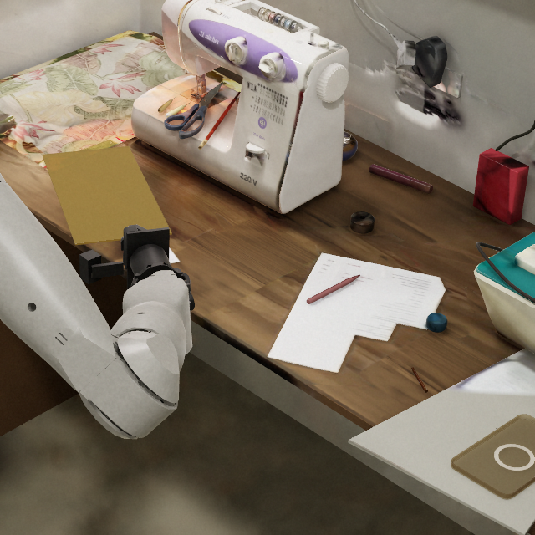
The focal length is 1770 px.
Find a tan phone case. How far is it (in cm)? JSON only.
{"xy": [504, 471], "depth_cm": 240.3}
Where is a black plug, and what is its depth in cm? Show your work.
Position in the image: (433, 62)
Opposite edges: (425, 83), (434, 36)
Apparent size = sqrt((434 - 425)^2 + (83 - 36)^2) = 48 px
True size: about 8.3 cm
Distance = focal length * true size / apparent size = 1770 * 8.3 / 48 = 306.1 cm
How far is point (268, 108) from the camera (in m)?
2.86
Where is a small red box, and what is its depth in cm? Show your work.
Position in the image: (492, 172)
Opposite edges: (495, 218), (505, 154)
Apparent size = sqrt((505 - 495)^2 + (218 - 154)^2) = 65 px
True size: about 10.9 cm
Distance = focal length * true size / apparent size = 1770 * 10.9 / 65 = 296.8 cm
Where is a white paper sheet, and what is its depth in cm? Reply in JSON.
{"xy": [308, 332], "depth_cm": 266.2}
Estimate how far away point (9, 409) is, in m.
3.57
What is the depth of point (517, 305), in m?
2.54
